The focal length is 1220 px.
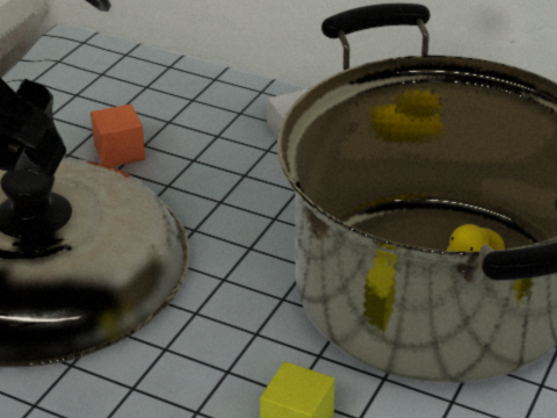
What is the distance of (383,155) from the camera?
892mm

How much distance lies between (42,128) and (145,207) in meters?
0.178

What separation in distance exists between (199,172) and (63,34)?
0.258 metres

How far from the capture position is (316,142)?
83.5 centimetres

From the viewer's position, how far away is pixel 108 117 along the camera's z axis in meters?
0.963

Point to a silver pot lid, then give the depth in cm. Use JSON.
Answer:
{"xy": [11, 282], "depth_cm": 80.2}

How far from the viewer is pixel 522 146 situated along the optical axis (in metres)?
0.865

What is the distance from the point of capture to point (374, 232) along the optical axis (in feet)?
2.940

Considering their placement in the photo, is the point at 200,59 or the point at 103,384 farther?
the point at 200,59

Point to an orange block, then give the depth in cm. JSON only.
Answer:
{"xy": [114, 139], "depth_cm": 95.3}

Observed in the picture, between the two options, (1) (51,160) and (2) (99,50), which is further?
(2) (99,50)

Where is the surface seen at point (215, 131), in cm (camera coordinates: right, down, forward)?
(-5.2, -6.4, 100.7)

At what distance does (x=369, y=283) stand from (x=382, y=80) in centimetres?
18.3

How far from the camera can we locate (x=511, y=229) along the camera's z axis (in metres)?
0.899

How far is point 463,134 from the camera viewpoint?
884mm

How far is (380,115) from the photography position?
2.852ft

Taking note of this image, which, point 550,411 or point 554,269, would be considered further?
point 550,411

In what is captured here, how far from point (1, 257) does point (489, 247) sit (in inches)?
13.20

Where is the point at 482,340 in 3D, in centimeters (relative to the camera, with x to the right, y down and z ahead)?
(12.5, 8.1, 74.5)
